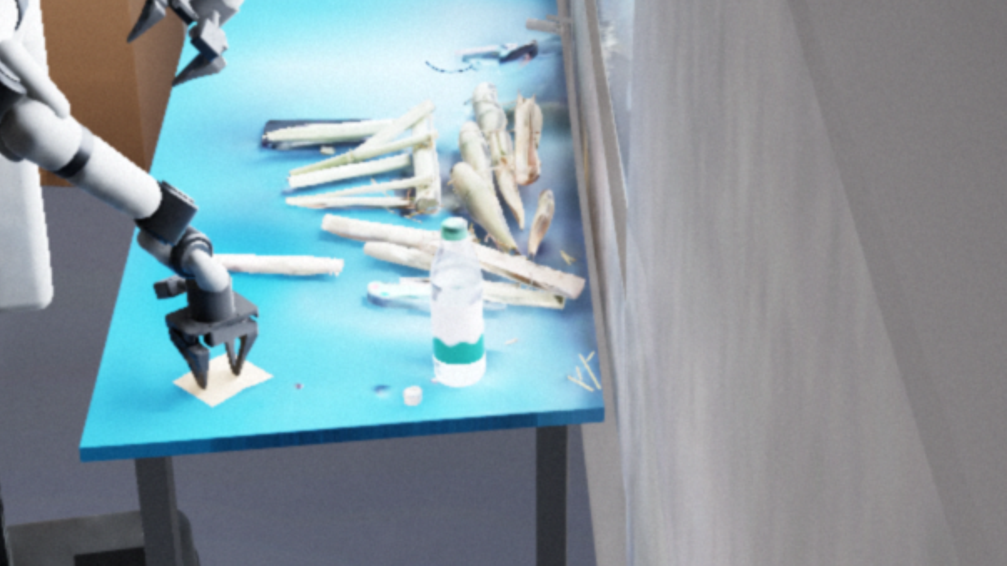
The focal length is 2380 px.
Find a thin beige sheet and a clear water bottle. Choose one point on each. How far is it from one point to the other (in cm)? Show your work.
Thin beige sheet: at (217, 384), depth ≈ 300.8 cm
Clear water bottle: at (450, 318), depth ≈ 291.7 cm
Gap in the image plane ≈ 30.0 cm
Depth gap = 300.8 − 291.7 = 9.1 cm
Straight-line distance = √(gap in the image plane² + depth gap²) = √(30.0² + 9.1²) = 31.3 cm
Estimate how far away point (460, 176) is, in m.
3.35
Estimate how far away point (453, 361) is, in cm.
295.4
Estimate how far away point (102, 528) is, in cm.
371.0
